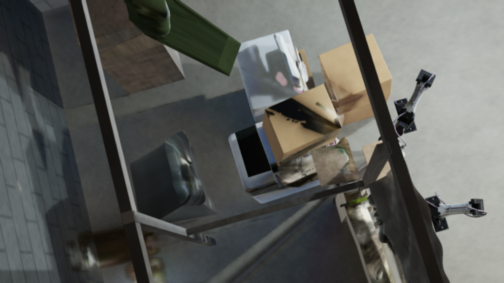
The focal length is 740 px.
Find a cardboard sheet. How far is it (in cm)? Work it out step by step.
Location: (338, 163)
Opposite edges: (315, 170), (352, 158)
Span in pixels = √((352 - 315)² + (170 - 158)²) = 39 px
Actual span ≈ 22.7 cm
Depth = focal length · actual span / span in pixels = 740 · 22.7 / 39 = 430.7 cm
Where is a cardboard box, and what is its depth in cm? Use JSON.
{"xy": [297, 118], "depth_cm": 431.0}
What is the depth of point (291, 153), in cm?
437.5
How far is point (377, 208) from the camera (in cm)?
405.4
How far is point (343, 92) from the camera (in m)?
4.783
